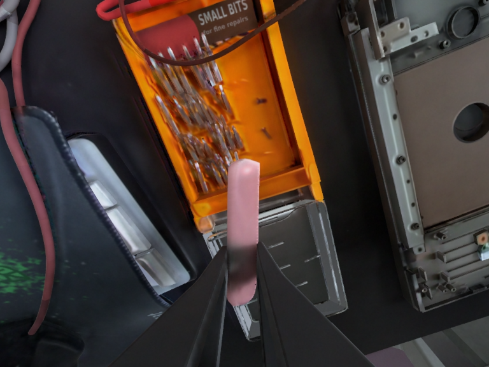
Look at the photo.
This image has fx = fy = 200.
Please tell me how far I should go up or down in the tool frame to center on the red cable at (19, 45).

103 mm up.

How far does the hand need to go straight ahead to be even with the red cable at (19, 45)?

60 mm.

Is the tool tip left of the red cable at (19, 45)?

No.

